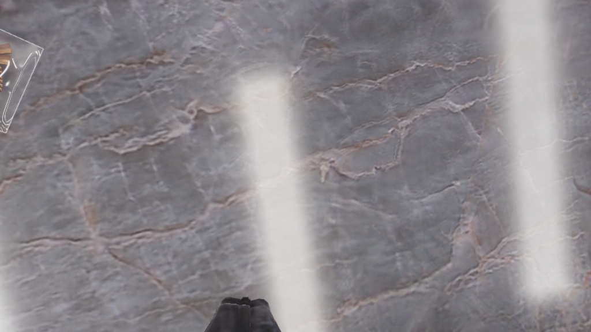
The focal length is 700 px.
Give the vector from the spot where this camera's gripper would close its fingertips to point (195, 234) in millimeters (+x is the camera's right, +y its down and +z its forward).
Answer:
(-35, 7, 169)

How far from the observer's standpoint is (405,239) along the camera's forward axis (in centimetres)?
32.2

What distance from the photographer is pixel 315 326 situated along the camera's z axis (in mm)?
322

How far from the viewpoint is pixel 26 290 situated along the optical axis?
0.975ft

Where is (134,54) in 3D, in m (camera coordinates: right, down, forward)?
(-0.066, -0.046, 0.287)

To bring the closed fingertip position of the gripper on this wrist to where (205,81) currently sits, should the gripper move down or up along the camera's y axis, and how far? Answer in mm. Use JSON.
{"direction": "up", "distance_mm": 59}

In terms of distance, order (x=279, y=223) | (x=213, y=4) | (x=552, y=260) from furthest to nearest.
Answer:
1. (x=552, y=260)
2. (x=279, y=223)
3. (x=213, y=4)

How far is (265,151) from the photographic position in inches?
11.96

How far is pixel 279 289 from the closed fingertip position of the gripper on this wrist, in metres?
0.183

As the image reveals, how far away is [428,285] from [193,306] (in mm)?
109

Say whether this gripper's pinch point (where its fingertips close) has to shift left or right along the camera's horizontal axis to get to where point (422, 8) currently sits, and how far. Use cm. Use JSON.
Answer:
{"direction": "right", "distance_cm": 6.3}

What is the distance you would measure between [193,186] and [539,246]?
16.6cm

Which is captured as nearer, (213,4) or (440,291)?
(213,4)

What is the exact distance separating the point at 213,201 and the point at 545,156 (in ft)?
0.508

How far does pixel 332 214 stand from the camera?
314 mm

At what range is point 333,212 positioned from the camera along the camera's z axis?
1.030 feet

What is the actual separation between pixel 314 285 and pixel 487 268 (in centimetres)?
8.4

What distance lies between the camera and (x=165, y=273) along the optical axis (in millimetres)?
306

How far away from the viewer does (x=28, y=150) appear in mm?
287

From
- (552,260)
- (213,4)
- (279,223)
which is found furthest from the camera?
(552,260)

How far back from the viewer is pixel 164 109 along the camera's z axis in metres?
0.293

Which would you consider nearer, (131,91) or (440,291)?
(131,91)

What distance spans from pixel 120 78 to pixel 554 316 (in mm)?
233

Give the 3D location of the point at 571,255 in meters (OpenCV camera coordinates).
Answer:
(0.133, 0.043, 0.338)

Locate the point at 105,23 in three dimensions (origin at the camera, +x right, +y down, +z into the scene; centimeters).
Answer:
(-7.7, -5.8, 28.3)

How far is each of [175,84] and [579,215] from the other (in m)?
0.199

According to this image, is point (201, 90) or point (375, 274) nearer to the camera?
point (201, 90)
